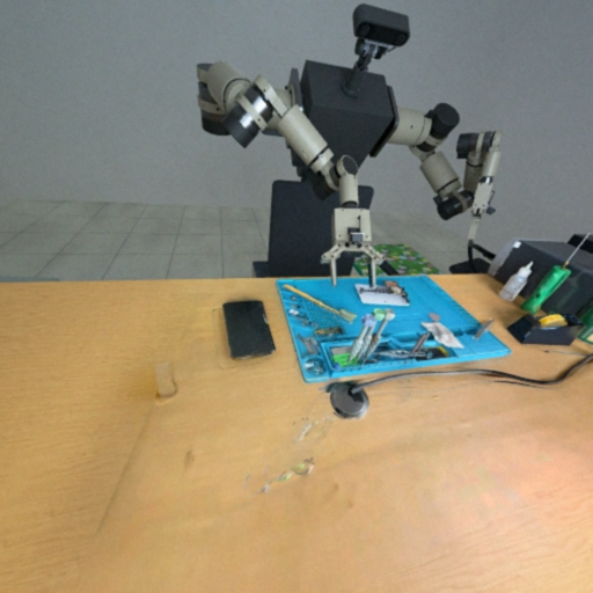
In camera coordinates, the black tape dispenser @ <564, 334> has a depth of 22.4 inches.
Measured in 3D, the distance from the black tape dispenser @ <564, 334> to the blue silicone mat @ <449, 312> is 8.9 inches.
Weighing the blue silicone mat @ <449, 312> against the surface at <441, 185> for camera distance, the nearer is the blue silicone mat @ <449, 312>.
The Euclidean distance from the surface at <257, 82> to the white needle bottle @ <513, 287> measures 32.4 inches.
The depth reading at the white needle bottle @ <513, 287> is 27.5 inches.
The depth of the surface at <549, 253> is 26.6 inches.
